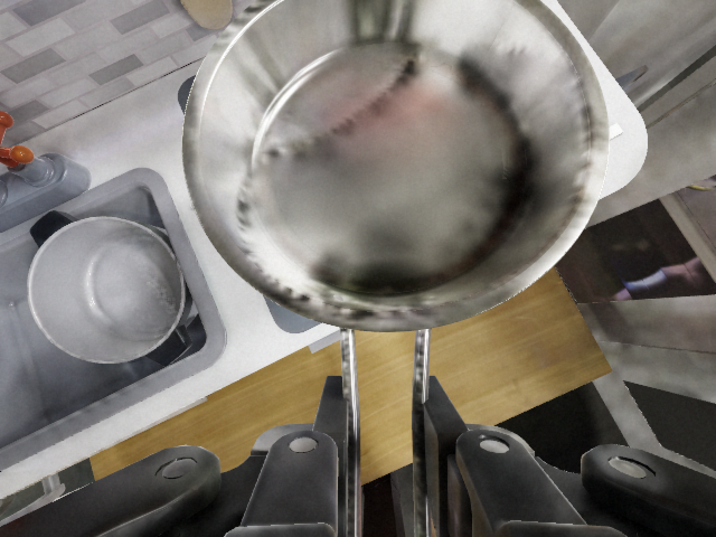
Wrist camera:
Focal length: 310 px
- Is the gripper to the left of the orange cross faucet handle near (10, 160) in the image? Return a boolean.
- false
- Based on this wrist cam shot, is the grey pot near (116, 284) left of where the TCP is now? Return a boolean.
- true
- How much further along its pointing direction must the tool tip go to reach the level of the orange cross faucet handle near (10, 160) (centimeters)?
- approx. 13 centimeters
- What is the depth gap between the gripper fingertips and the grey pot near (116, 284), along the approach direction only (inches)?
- approx. 9 inches
